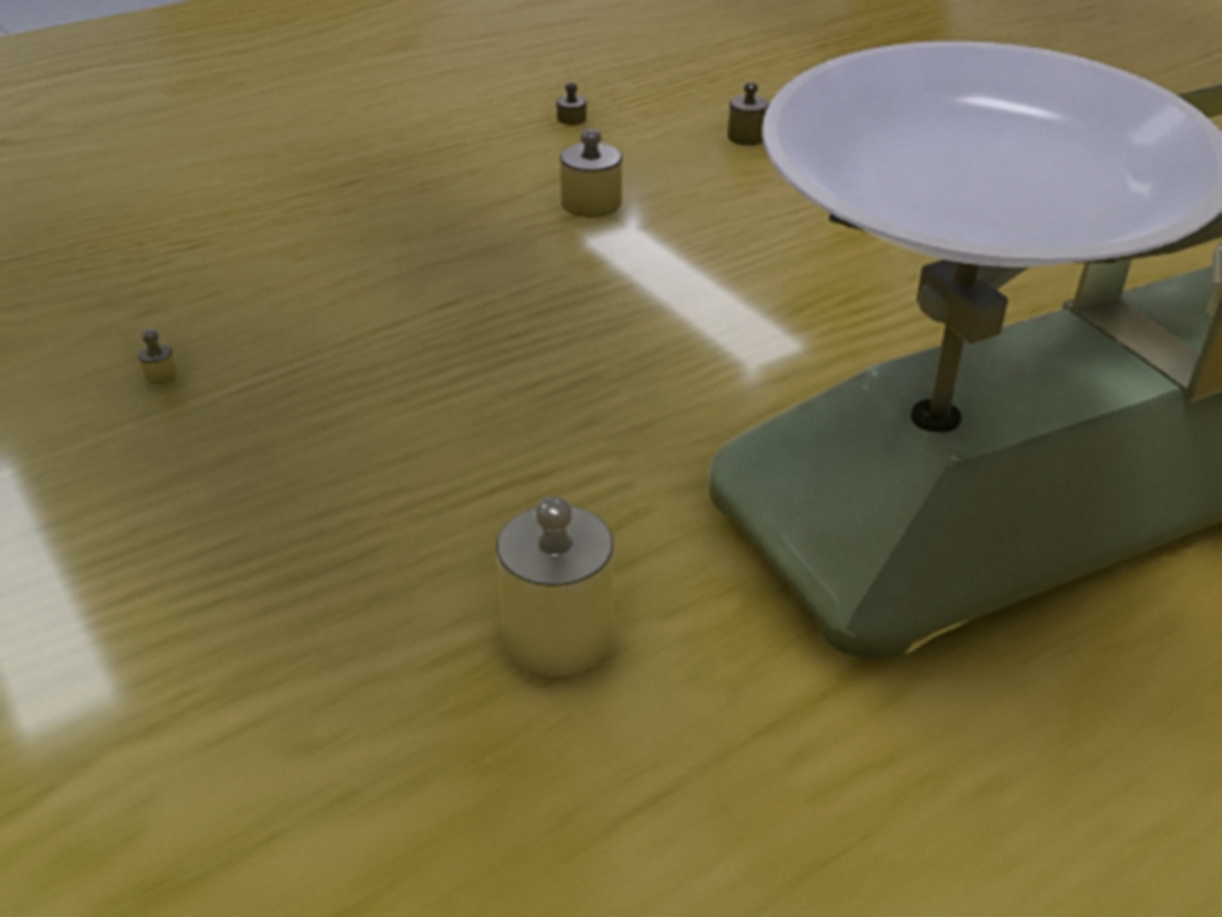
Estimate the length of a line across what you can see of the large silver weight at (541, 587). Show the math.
Real size ≈ 2.3 cm
Edge pixels: (498, 587), (612, 587)
Size in pixels = 612 - 498 = 114 px
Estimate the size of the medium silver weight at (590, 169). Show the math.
Real size ≈ 2.8 cm
Edge pixels: (590, 129), (590, 217)
Size in pixels = 217 - 129 = 88 px
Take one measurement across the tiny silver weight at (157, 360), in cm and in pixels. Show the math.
Real size ≈ 1.5 cm
Edge pixels: (147, 330), (164, 382)
Size in pixels = sqrt((164 - 147)^2 + (382 - 330)^2) = 55 px
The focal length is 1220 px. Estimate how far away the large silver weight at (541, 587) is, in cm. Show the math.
Depth = focal length * real size / size in pixels = 1220 * 2.3 / 114 = 24.6 cm
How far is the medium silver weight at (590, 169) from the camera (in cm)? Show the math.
Depth = focal length * real size / size in pixels = 1220 * 2.8 / 88 = 38.8 cm
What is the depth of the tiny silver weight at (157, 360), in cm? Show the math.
Depth = focal length * real size / size in pixels = 1220 * 1.5 / 55 = 33.3 cm
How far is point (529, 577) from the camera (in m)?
0.234
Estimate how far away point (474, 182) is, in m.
0.420
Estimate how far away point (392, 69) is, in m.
0.497
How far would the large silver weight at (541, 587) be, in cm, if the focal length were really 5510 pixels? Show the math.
Depth = focal length * real size / size in pixels = 5510 * 2.3 / 114 = 111.2 cm
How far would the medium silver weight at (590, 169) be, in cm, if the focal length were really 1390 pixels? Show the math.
Depth = focal length * real size / size in pixels = 1390 * 2.8 / 88 = 44.2 cm
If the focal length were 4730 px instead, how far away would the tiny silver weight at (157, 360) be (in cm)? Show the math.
Depth = focal length * real size / size in pixels = 4730 * 1.5 / 55 = 129.0 cm
